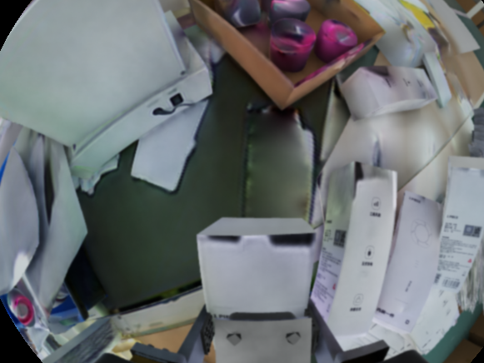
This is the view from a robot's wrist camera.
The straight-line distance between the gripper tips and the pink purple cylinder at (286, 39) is 29.7 cm.
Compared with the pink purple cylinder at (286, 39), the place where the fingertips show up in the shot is lower.
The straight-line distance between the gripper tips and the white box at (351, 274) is 10.2 cm.
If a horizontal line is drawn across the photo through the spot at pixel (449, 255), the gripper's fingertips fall below it.
